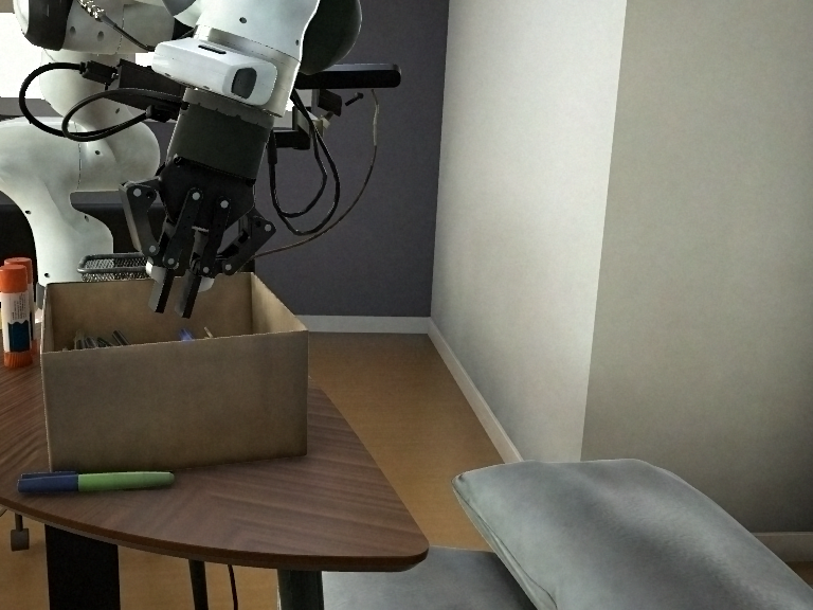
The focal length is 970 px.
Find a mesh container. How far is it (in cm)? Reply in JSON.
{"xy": [86, 271], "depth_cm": 97.0}
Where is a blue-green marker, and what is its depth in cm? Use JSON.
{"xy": [70, 484], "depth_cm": 71.3}
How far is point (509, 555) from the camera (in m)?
1.196
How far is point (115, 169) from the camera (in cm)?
142.8
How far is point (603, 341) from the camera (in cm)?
251.7
